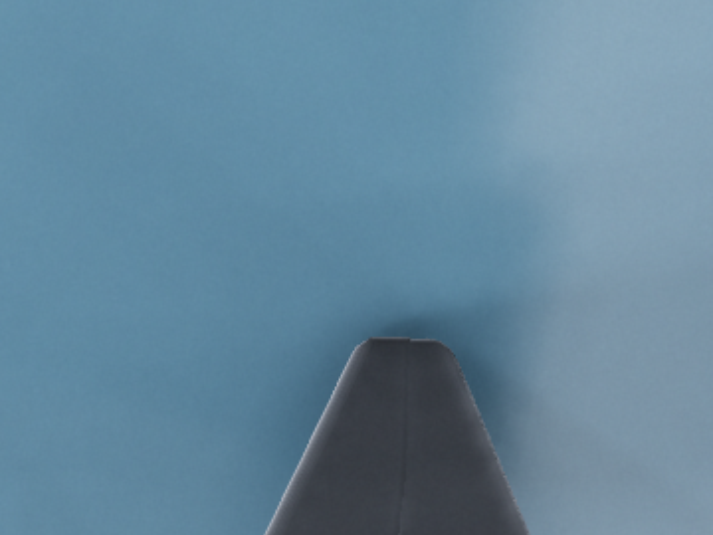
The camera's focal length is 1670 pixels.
Question: How far does the camera sit from the spot at pixel (662, 76)?
Answer: 0.094 metres

Question: How far does the camera sit from the spot at pixel (484, 222)?
Answer: 0.098 metres

Question: How far does the camera sit from the spot at pixel (646, 161)?
Answer: 0.098 metres

Question: How far does the camera sit from the spot at pixel (587, 143)?
Answer: 0.096 metres

